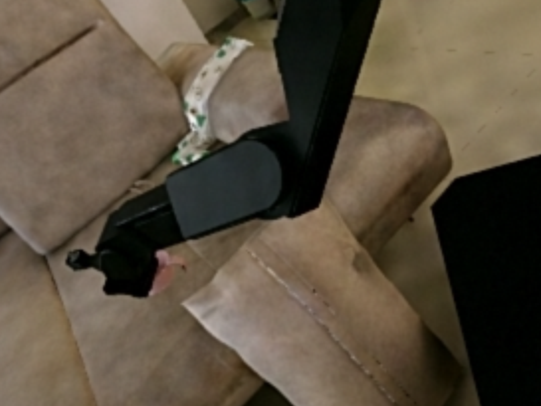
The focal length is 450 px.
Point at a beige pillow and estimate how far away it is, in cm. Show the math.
Location: (399, 369)
Edges: (285, 395), (392, 284)
Size in pixels = √((392 − 285)² + (395 − 284)²) = 154 px
Real size ≈ 25.5 cm
Depth = focal length × real size / size in pixels = 450 × 25.5 / 154 = 74.5 cm
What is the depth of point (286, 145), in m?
0.458
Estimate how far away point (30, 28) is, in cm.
114.9
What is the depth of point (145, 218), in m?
0.592
